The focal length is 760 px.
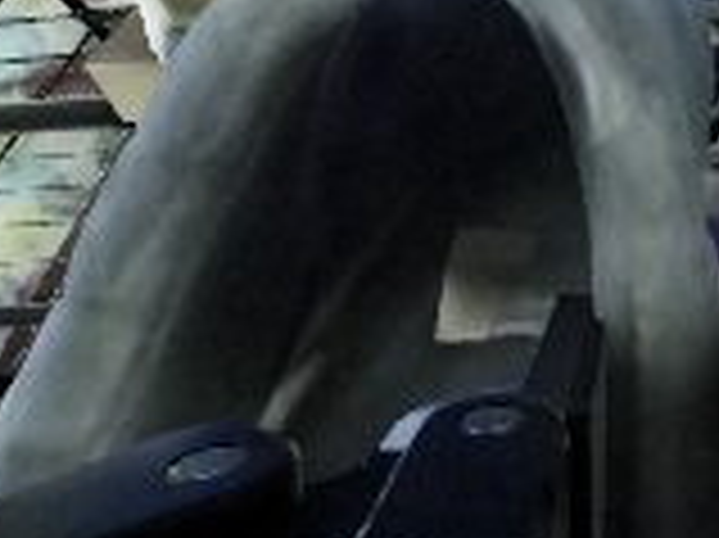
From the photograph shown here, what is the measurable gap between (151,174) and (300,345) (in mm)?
44

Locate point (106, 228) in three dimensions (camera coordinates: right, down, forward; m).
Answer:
(-0.030, -0.007, 0.120)

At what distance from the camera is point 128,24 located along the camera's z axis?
33.4cm

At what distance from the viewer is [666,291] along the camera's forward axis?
8.6 centimetres

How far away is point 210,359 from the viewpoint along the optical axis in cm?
13.4

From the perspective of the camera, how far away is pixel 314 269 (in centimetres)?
16.2

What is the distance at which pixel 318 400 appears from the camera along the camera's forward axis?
137 mm

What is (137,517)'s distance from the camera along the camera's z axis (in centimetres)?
5.9

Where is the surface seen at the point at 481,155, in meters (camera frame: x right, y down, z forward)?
(0.027, -0.025, 0.168)

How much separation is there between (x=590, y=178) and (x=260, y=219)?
0.07 meters

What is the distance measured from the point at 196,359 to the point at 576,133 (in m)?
0.07

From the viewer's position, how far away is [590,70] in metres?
0.09

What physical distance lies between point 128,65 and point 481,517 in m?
0.29

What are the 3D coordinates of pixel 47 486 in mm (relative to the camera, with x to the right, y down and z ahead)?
(-18, 13, 66)

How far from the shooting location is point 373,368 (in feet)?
0.45

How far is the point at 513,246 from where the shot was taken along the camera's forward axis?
5.58 inches
